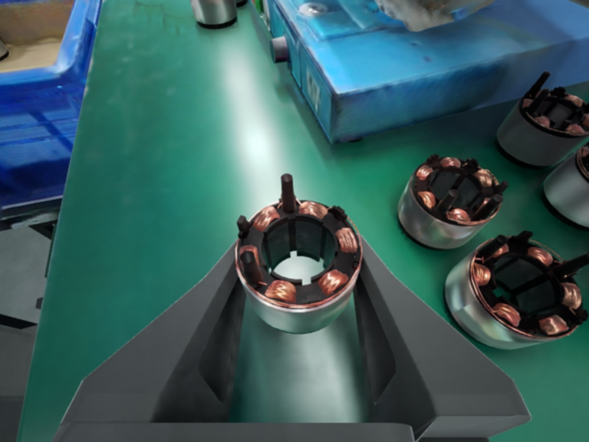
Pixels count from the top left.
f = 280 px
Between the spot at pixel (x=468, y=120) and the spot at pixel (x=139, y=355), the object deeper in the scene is the spot at pixel (x=468, y=120).
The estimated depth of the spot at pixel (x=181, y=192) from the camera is 205mm.
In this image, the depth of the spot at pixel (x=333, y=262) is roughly 104mm.
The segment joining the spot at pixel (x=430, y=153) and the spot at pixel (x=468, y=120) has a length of 55mm.
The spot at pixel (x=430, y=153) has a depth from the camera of 218mm.
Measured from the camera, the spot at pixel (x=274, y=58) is 234mm away.
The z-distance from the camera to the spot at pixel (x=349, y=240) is 108mm.
